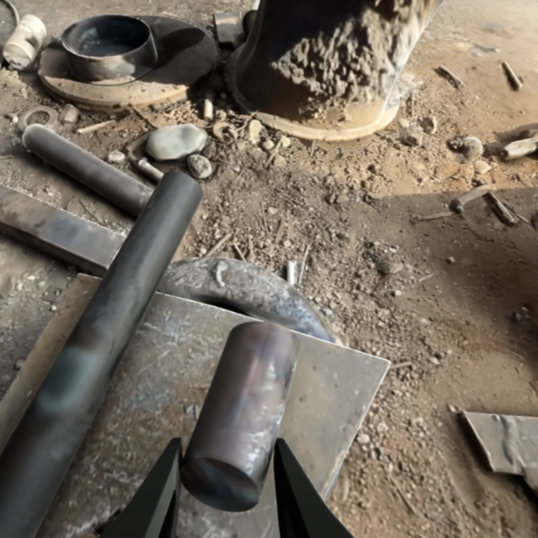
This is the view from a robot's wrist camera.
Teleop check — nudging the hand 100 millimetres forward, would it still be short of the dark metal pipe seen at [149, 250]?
No
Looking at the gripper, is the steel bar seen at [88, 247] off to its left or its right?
Left
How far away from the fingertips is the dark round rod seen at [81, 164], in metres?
Roughly 0.338 metres
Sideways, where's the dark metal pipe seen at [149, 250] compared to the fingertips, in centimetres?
Left: 4.1 centimetres
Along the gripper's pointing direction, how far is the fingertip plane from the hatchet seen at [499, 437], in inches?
Roughly 3.9 inches
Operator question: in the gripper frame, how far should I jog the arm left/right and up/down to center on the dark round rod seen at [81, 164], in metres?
Left: 0.165 metres and up: 0.086 metres
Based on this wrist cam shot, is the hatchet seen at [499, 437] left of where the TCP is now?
No
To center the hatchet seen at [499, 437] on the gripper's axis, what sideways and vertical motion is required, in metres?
Right: 0.206 metres and down: 0.106 metres
